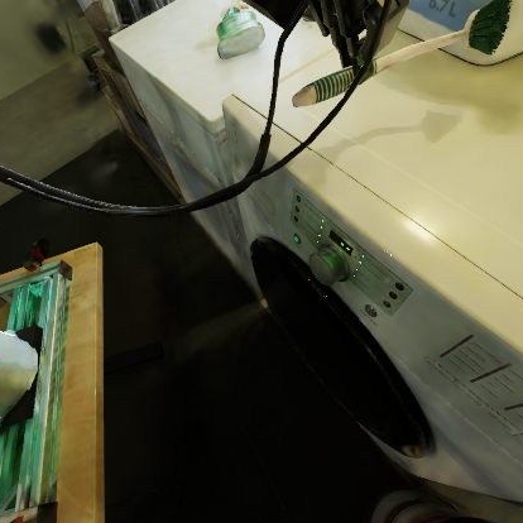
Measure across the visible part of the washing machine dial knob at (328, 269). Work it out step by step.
Real span: about 4.8 cm
Edges: (319, 250), (335, 282)
Span in pixels = sqrt((335 - 319)^2 + (282 - 250)^2) = 36 px
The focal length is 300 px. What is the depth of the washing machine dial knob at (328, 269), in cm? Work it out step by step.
Distance = focal length * real span / span in pixels = 300 * 4.8 / 36 = 40.0 cm
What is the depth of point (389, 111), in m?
0.417
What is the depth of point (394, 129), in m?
0.398
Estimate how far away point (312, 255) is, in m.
0.407
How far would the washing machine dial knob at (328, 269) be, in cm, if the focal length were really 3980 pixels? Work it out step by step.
Distance = focal length * real span / span in pixels = 3980 * 4.8 / 36 = 530.7 cm
